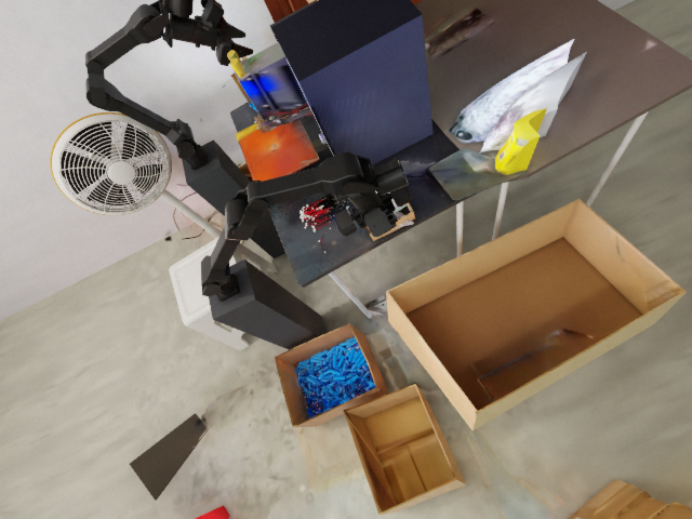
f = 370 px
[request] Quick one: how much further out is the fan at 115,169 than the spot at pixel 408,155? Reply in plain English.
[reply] The depth of the fan at 115,169 exceeds that of the spot at pixel 408,155 by 7.4 inches.
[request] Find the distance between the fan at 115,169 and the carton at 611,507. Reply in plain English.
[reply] The real-world distance between the fan at 115,169 and the carton at 611,507 is approximately 74.5 inches.
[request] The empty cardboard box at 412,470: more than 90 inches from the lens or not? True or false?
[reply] False.
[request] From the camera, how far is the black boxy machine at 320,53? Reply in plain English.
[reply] The black boxy machine at 320,53 is at a depth of 31.8 inches.
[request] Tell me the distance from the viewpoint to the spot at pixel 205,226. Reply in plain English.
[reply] The distance from the camera to the spot at pixel 205,226 is 76.1 inches.
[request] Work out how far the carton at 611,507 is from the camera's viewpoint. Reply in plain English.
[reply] From where the picture was taken, the carton at 611,507 is about 41.8 inches away.
